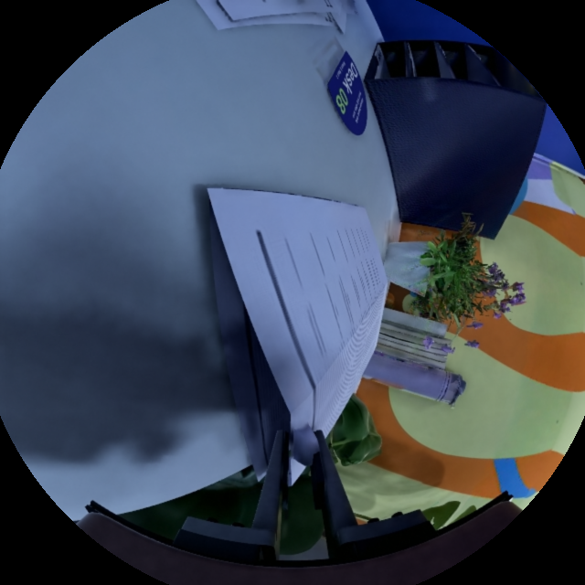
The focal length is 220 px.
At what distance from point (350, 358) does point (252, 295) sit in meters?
0.102

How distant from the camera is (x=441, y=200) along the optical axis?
355 mm

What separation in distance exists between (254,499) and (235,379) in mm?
207

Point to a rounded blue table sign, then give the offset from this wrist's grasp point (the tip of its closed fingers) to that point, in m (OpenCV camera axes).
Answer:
(340,81), offset (0.043, -0.298, 0.035)

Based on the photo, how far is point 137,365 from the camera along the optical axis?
73 millimetres

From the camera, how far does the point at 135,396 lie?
2.84 inches

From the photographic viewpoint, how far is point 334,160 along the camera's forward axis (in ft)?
0.546

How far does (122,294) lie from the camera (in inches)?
2.52

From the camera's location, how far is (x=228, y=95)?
73 mm

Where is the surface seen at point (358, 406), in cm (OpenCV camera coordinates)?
(12.6, 21.6, 36.3)

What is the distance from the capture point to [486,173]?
22.4 centimetres

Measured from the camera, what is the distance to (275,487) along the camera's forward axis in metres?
0.061

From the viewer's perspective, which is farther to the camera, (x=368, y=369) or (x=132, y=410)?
(x=368, y=369)

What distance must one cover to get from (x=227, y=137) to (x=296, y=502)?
0.381 metres

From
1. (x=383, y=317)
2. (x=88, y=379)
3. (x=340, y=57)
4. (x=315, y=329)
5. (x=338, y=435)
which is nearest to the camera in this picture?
(x=88, y=379)

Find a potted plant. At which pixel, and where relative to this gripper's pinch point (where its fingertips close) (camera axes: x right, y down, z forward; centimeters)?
[409,266], offset (21.1, -13.7, 25.6)

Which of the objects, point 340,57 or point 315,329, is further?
point 340,57

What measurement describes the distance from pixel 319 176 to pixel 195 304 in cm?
13.1

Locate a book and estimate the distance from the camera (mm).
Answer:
(391, 345), 404 mm

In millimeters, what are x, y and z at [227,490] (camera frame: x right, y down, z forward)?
(-74, 225, 168)
